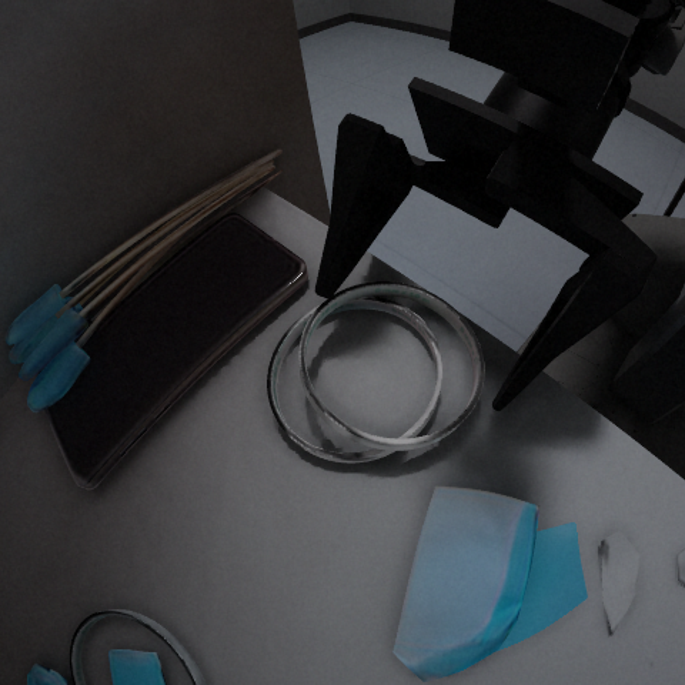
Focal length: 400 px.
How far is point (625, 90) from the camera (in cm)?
13.5
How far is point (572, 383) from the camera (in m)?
0.689
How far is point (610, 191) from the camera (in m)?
0.124
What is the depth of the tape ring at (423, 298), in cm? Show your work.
Actual span ≈ 8.2 cm
Edge pixels: (325, 300), (454, 429)
Apparent span = √((454 − 325)² + (429 − 300)²) = 182 px
Distance from the camera = focal length × actual span ÷ apparent span = 400 × 8.2 ÷ 182 = 18.0 cm
